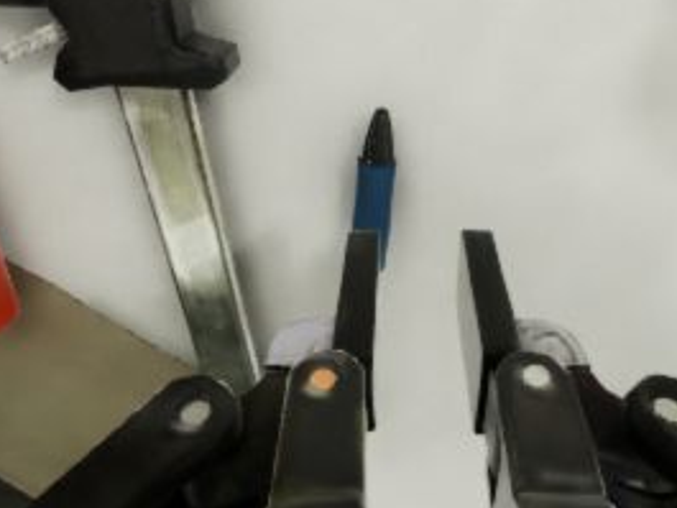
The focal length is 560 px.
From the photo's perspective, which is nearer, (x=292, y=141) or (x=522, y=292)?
(x=292, y=141)

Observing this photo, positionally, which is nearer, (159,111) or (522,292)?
(159,111)

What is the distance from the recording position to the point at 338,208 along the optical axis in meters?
0.18

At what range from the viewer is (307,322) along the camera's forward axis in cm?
11.1

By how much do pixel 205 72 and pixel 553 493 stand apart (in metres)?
0.11

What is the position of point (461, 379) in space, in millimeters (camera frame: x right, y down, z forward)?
(49, 43, 221)

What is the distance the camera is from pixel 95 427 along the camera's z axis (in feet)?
0.83

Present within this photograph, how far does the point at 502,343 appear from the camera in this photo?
0.326 feet

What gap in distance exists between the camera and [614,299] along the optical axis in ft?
0.63

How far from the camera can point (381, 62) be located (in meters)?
0.15

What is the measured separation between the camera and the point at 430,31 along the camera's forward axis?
141mm

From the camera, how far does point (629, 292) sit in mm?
188

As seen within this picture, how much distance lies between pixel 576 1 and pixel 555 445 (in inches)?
4.32

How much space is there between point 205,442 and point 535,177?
121 mm

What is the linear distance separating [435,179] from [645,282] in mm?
82

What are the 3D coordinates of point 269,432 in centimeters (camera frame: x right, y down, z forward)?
(-0.9, 2.5, 9.3)
